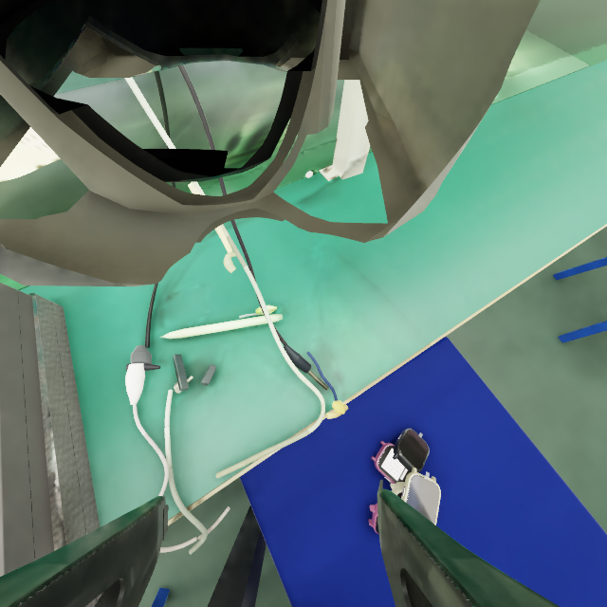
<question>Next, the distance between the white cable near (248,270) and the watch near (407,445). Use cm. Round it. Answer in a sentence.</question>
<answer>It's about 31 centimeters.</answer>
<question>Depth estimate for the dark grey foam tray near (73,464), please. Use cm. Round it. Answer in a sentence.</question>
<answer>The dark grey foam tray near (73,464) sits about 24 centimeters away.</answer>
<question>How far does the white cable near (248,270) lie from the point of view of this shot in cm? Round it. Tell me briefly.</question>
<answer>Maybe 26 centimeters.</answer>
<question>How far into the scene is the pale green stick near (250,322), counting from the camera in cm? Round it. Tell me briefly.</question>
<answer>31 centimeters or so.</answer>
<question>What's the depth to the watch near (407,445) in cm? Round it. Tell me briefly.</question>
<answer>Estimated at 34 centimeters.</answer>
<question>At what distance from the camera does the surface at (17,323) appear in cm? Round it. Tell me briefly.</question>
<answer>Roughly 25 centimeters.</answer>
<question>closer one? the surface at (21,469) / the surface at (16,566)
Tell me briefly.</question>
<answer>Closer: the surface at (16,566)</answer>
